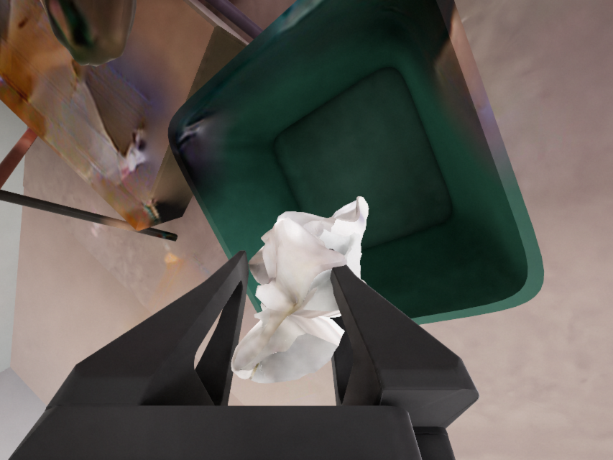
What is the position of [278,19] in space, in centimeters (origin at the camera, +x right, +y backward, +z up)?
(-2.7, -23.0, 19.5)

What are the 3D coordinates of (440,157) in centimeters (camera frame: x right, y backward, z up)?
(20.6, -39.0, 11.1)

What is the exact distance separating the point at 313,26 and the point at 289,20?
0.101 feet

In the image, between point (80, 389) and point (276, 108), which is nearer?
point (80, 389)

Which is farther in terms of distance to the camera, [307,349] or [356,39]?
[356,39]

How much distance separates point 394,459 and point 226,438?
0.03m

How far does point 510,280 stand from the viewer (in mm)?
246

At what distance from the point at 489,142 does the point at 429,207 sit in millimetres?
253

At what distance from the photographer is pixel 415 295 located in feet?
1.00

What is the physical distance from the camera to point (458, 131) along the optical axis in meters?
0.26

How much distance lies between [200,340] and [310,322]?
0.04 meters

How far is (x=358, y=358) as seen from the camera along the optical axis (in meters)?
0.06

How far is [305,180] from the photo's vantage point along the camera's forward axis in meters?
0.51

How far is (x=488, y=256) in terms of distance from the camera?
293 mm

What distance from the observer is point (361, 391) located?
6.1 cm

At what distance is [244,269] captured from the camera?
119 mm

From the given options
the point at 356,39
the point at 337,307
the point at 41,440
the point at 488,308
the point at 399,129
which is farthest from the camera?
the point at 399,129
